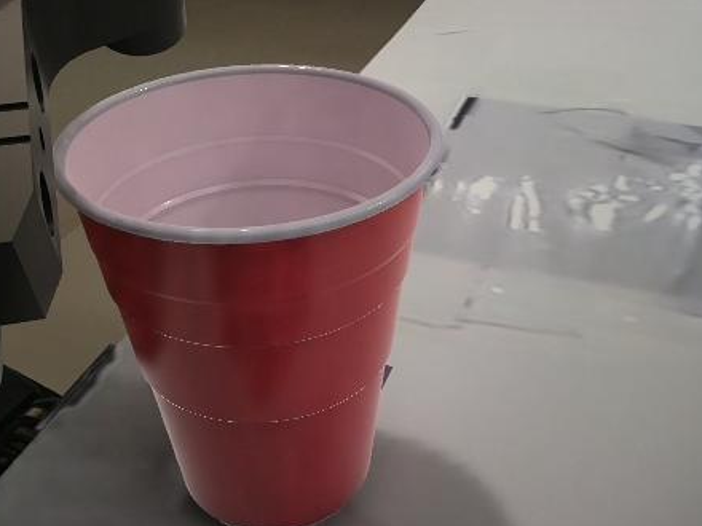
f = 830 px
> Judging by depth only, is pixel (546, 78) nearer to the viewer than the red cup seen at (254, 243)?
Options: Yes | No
No
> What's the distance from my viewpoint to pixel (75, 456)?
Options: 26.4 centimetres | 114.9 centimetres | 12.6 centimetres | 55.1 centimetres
26.4 centimetres
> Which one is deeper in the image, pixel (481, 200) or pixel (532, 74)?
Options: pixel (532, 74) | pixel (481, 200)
pixel (532, 74)
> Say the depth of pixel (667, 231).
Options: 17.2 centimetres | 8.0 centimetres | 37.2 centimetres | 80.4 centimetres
37.2 centimetres
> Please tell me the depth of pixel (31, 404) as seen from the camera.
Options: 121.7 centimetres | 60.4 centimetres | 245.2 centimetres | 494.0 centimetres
60.4 centimetres
